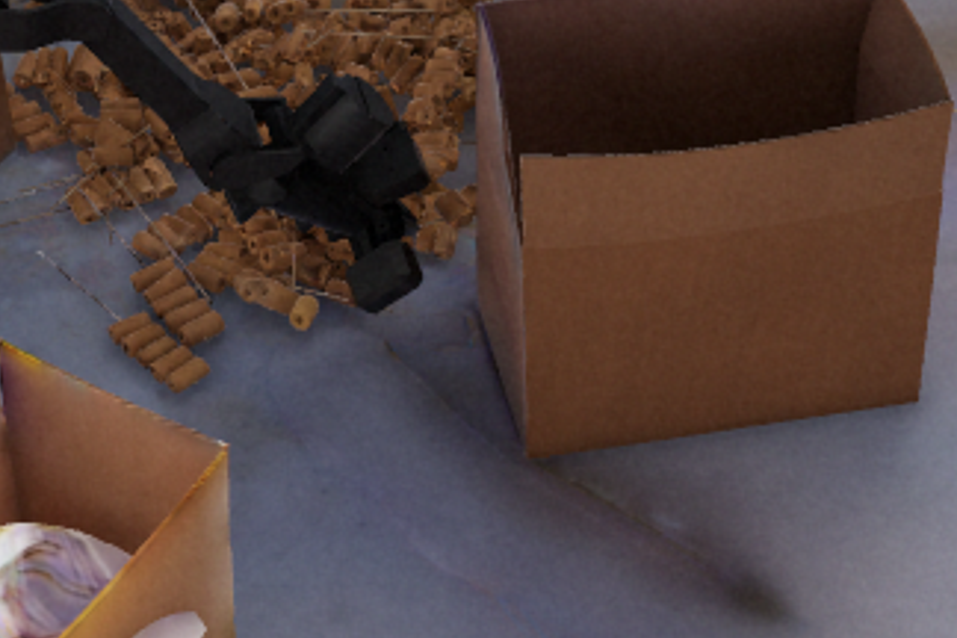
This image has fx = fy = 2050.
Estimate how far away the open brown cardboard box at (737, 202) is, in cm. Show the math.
Actual size ≈ 39.5 cm
Opposite edges: (475, 232), (941, 180)
Size in pixels = √((941 - 475)² + (232 - 180)²) = 469 px
Depth = focal length × actual size / size in pixels = 2050 × 39.5 / 469 = 172.7 cm
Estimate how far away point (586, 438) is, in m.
1.742
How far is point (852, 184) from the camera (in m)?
1.598
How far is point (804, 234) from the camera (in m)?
1.626
